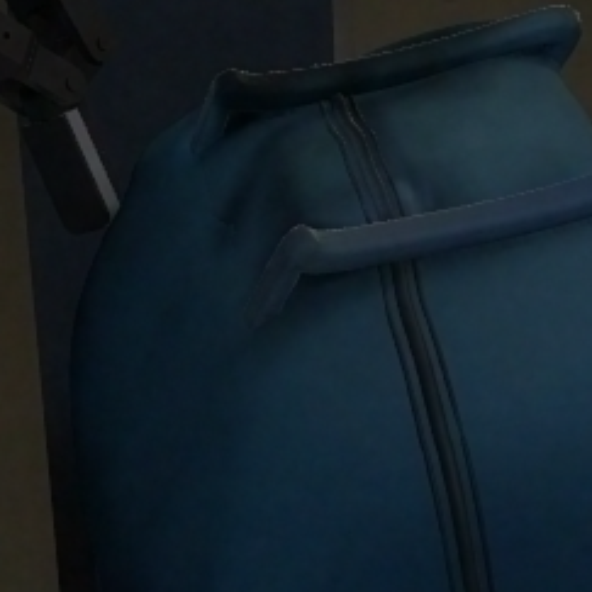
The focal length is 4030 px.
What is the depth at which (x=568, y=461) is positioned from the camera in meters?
1.005

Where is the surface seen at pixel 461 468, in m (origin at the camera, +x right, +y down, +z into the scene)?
(0.041, 0.043, 0.999)

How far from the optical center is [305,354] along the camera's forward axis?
3.302 feet

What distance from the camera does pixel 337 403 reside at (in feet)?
3.278

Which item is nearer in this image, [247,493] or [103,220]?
[247,493]

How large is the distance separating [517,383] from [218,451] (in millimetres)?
77

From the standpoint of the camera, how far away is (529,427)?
100.4 centimetres

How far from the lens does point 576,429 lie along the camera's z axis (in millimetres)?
1006

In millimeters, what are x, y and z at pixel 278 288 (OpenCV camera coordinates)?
(-4, -2, 1009)

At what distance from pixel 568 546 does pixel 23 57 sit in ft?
0.987

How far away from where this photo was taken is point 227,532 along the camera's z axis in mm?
1002

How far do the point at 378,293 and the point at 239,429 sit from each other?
0.051m

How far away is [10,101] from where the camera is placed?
1.256m

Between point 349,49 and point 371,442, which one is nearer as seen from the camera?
point 371,442

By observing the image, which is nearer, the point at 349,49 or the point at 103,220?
the point at 103,220

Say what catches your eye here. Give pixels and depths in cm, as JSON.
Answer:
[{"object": "dark blue bag", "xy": [483, 425], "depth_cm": 100.2}]

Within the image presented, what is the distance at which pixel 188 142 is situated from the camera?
109.4cm

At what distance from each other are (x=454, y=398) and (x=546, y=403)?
0.023m
